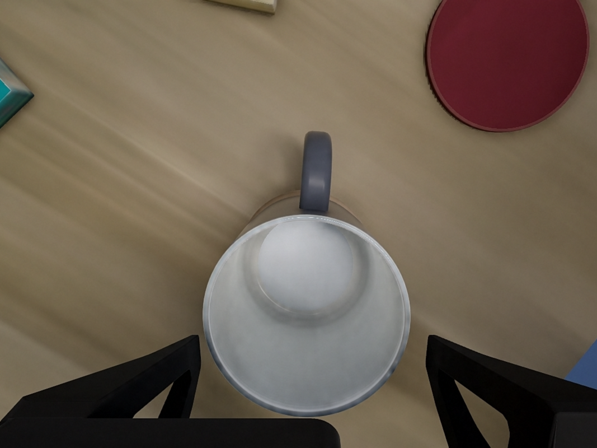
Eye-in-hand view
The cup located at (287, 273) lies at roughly 24.4 cm from the camera.
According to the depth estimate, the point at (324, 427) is 8.4 cm from the camera.
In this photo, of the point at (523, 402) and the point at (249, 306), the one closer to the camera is the point at (523, 402).
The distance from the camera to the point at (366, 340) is 20.0 cm.
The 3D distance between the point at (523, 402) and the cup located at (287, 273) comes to 15.8 cm.
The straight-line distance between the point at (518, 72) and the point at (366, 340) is 17.5 cm.
